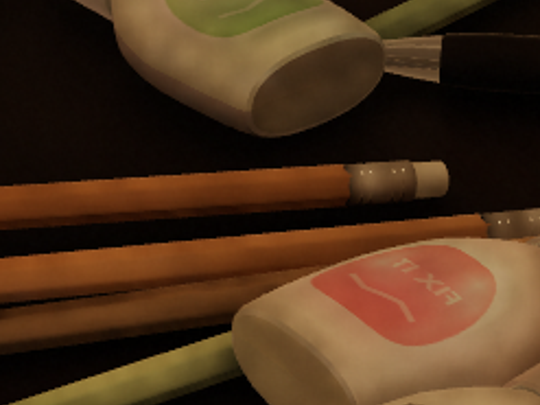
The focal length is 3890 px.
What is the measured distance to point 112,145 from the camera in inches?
27.91

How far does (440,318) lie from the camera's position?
620 mm

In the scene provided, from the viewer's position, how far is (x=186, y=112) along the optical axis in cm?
72.1

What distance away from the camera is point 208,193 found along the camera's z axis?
0.674 metres

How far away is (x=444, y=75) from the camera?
0.725m

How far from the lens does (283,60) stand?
0.701 meters

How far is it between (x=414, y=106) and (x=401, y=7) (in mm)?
27

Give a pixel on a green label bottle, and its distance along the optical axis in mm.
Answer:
(298,75), 705 mm

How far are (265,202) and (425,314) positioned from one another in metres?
0.065

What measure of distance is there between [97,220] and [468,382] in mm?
85

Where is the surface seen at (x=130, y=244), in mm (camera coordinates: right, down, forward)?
(-24, 7, 678)

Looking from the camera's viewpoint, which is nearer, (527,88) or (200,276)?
(200,276)

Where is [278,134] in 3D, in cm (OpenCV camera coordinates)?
(0.2, -1.2, 70.7)

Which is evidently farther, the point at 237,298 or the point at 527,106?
the point at 527,106

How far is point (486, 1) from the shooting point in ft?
2.485

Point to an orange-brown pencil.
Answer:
(143,316)

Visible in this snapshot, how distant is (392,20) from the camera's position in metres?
0.739
